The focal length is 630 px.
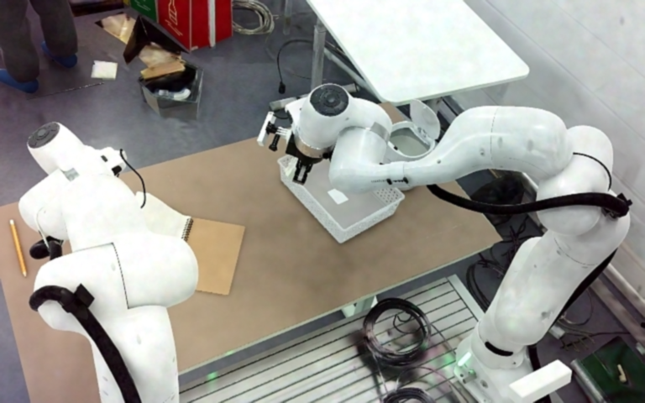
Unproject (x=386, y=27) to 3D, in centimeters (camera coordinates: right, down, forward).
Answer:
(23.3, -63.1, 229.0)

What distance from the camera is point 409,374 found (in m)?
1.572

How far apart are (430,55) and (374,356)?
1.122m

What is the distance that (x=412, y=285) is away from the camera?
266.5 cm

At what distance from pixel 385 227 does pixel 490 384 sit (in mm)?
470

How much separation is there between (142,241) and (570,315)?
2231 millimetres

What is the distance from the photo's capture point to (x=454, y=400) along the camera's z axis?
5.055ft

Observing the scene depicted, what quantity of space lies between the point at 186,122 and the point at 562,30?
1.785 meters

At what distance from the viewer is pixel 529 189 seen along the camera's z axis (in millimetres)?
3069

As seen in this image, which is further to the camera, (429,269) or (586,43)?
(586,43)

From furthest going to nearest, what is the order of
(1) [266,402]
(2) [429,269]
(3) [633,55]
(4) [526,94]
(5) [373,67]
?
1. (4) [526,94]
2. (3) [633,55]
3. (5) [373,67]
4. (2) [429,269]
5. (1) [266,402]

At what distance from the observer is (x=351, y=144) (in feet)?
3.849

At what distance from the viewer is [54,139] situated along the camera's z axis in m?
1.191

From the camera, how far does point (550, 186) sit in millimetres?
1037

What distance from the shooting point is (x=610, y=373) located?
94.13 inches

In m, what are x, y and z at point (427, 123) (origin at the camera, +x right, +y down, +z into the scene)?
(0.282, -0.209, 1.703)

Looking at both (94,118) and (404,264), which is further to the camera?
(94,118)

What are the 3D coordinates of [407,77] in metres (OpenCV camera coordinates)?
(0.285, -0.414, 2.111)

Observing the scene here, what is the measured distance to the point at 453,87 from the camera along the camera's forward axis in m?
2.105

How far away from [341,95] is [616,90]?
5.858ft

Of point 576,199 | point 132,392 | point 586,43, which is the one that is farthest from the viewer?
point 586,43

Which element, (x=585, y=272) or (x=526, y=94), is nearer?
(x=585, y=272)

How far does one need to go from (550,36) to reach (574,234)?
1934 millimetres
